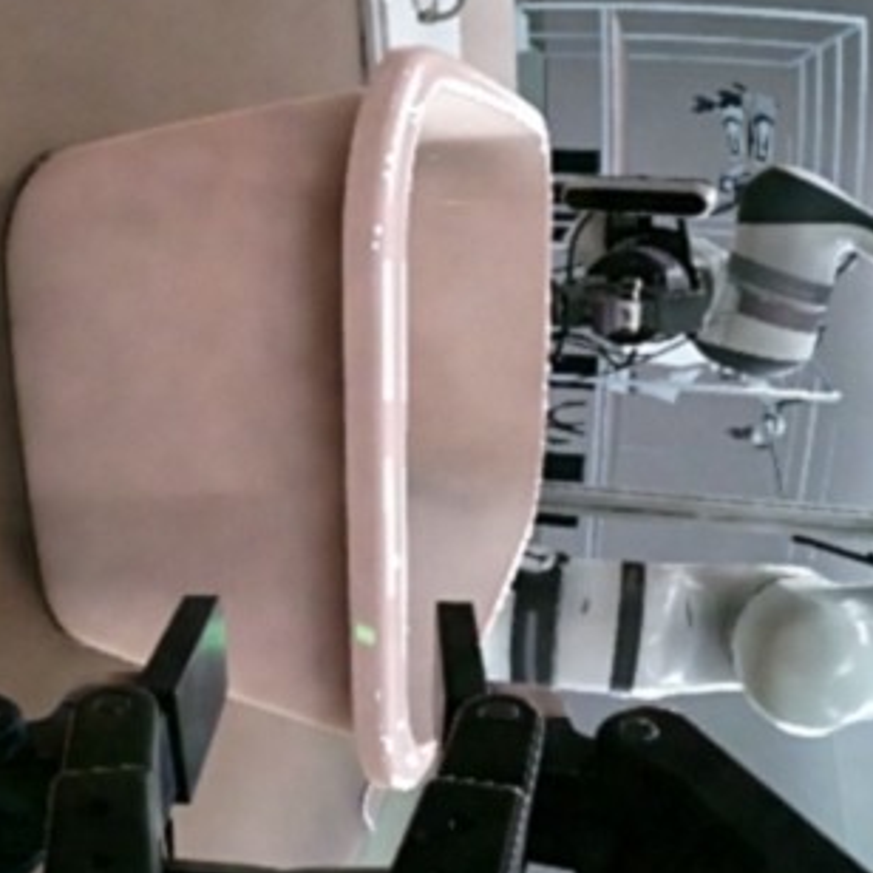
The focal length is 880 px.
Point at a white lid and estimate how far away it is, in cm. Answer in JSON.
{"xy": [423, 7], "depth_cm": 64.7}
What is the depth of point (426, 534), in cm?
46.8
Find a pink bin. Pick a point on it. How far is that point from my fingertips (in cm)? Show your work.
Where the fingertips would meet: pixel (330, 642), depth ≈ 16.2 cm
Pink bin: pixel (341, 477), depth ≈ 23.3 cm
Forward = object depth − fingertip depth = 23.3 − 16.2 = 7.1 cm
Right of the fingertips ≈ -0.1 cm
Down from the fingertips ≈ -2.8 cm
Distance = √(forward² + right² + down²) = √(7.1² + (-0.1)² + (-2.8)²) = 7.6 cm
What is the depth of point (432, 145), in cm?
45.5
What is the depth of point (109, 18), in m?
0.304
